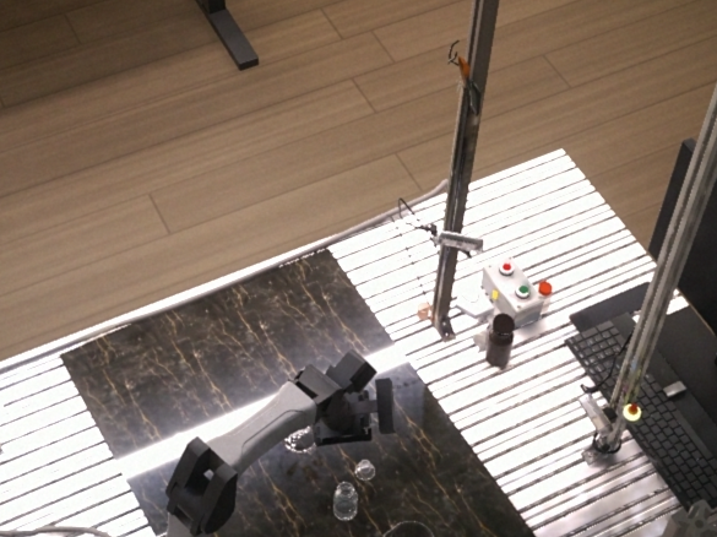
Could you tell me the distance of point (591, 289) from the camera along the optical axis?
263.7cm

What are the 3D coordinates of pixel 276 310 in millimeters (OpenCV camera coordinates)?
(-171, 88, 2590)

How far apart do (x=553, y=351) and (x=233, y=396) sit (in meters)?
0.658

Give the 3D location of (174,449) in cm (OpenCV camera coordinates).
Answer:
(-35.2, 34.6, 238.9)

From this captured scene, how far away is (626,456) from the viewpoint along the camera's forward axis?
2395 mm

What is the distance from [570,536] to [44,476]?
3.250 ft

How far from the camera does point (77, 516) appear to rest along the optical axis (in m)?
2.301

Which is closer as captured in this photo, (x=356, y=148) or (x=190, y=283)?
(x=190, y=283)

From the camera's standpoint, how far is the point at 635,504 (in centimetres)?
234.7

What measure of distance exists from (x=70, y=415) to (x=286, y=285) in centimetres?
51.9

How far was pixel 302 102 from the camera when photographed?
13.164 ft

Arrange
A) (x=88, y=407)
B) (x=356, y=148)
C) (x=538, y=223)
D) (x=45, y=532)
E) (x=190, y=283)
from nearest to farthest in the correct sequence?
(x=45, y=532) < (x=88, y=407) < (x=538, y=223) < (x=190, y=283) < (x=356, y=148)

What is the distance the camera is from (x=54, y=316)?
3.486 meters

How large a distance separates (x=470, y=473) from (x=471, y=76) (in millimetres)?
803

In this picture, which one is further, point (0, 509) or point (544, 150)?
point (544, 150)

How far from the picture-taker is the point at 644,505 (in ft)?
7.652

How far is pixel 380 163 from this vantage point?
3.856m

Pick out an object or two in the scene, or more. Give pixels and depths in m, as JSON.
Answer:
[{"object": "clear glass bottle", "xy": [345, 489], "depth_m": 2.274}, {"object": "dark brown bottle", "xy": [498, 356], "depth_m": 2.478}, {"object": "switch box", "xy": [509, 288], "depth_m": 2.556}, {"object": "white pentagonal block", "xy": [477, 308], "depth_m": 2.582}]
